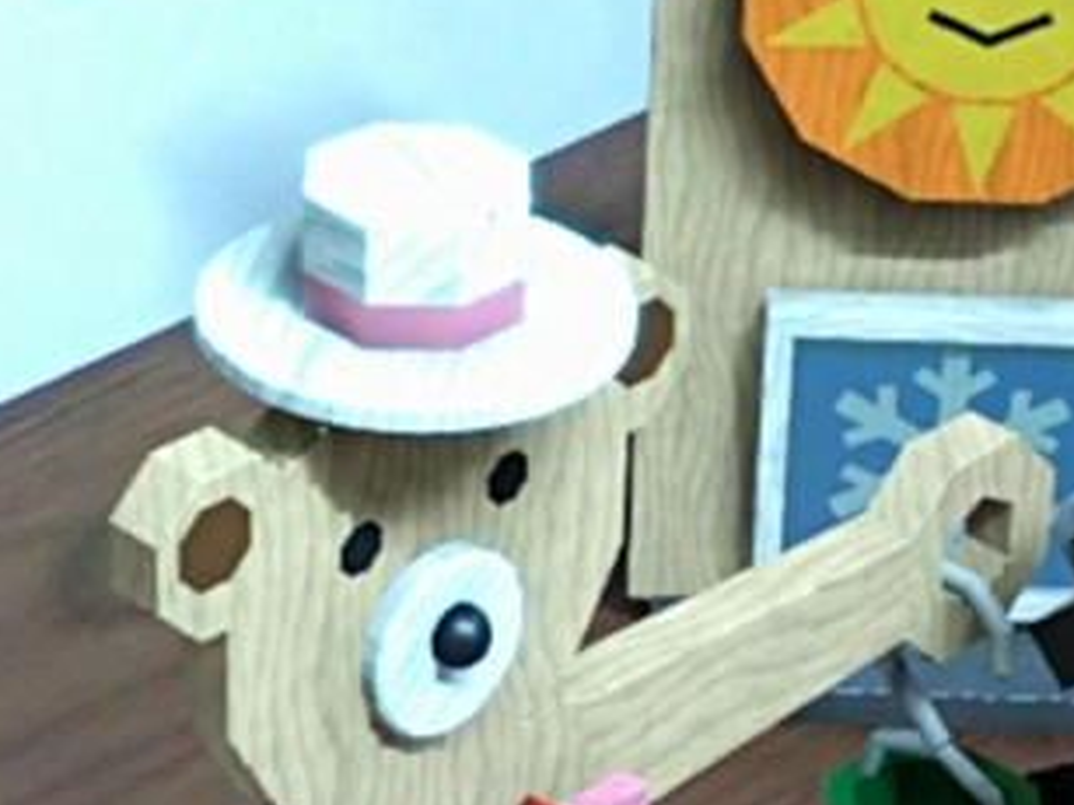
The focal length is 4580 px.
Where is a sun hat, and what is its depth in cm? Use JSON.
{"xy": [435, 334], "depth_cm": 73.0}
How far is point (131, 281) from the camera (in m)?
1.283
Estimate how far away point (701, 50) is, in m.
1.083
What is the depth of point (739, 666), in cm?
83.4
